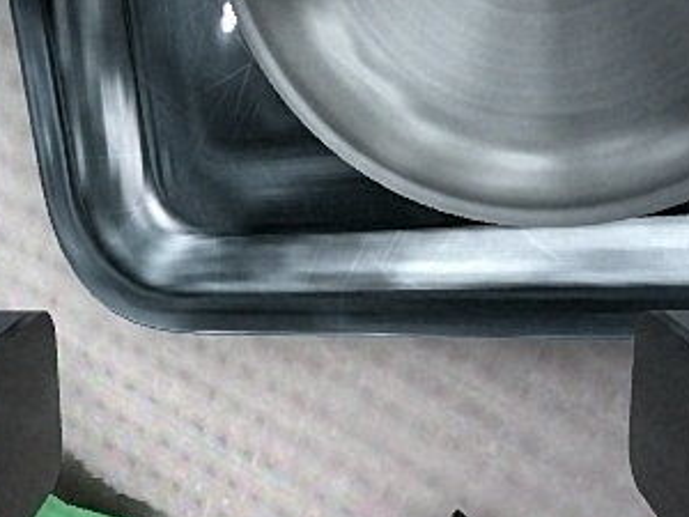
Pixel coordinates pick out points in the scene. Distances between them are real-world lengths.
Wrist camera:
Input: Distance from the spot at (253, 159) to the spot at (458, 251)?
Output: I get 5.8cm.
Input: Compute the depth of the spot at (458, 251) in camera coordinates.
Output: Roughly 20.8cm from the viewpoint.
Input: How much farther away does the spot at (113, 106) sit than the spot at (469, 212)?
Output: About 4.2cm.
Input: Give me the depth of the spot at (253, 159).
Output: The depth is 23.0cm.
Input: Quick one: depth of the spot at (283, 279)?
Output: 22.2cm, roughly.
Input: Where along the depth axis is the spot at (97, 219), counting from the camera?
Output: 23.8cm, roughly.
